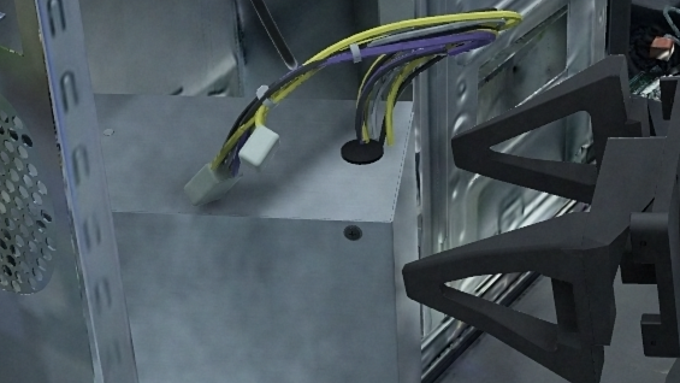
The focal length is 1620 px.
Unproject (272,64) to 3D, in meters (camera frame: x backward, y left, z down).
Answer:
(-0.836, 0.035, -0.066)

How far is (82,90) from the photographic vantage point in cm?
48.8

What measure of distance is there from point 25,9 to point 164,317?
0.670 feet

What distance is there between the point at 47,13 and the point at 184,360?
0.730ft

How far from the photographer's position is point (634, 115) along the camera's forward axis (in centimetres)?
66.3

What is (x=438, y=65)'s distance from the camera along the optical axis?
69.2 centimetres

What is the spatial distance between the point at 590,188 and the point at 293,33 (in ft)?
0.72

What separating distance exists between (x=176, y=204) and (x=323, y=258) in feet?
0.20

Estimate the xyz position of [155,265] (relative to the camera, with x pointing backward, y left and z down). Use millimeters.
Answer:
(-626, 71, 29)

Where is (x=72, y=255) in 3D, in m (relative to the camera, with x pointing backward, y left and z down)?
(-0.513, 0.085, 0.020)

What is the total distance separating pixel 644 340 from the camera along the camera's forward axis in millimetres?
596

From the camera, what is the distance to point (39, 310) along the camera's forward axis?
54.2 cm

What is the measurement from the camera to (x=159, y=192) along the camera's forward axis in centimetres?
62.3

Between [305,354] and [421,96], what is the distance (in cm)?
12.5

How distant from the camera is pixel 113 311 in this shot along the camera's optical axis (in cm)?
53.5

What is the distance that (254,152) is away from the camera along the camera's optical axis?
0.56 metres

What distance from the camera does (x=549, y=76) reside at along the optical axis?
82.3 cm
